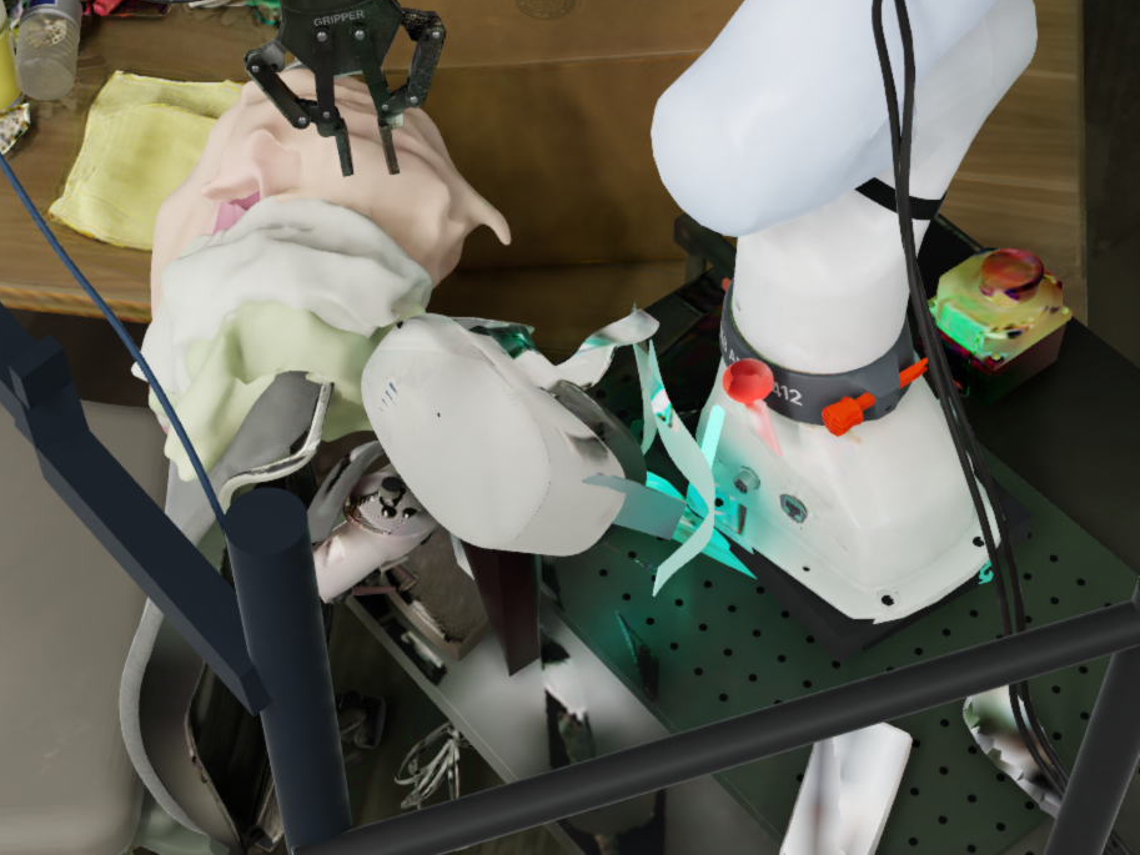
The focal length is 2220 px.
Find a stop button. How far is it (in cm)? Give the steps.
Location: (1012, 297)
Edges: (961, 262), (1036, 374)
Size in pixels = sqrt((1036 - 961)**2 + (374 - 262)**2) = 135 px
Real size ~ 10.1 cm
Distance = focal length * real size / size in pixels = 2220 * 10.1 / 135 = 166.1 cm
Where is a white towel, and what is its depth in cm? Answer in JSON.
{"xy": [353, 252], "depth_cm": 159.3}
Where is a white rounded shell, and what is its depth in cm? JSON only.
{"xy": [473, 388], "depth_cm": 133.1}
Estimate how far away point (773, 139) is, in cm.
120.3
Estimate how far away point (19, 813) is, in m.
1.87
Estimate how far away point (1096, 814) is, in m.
1.29
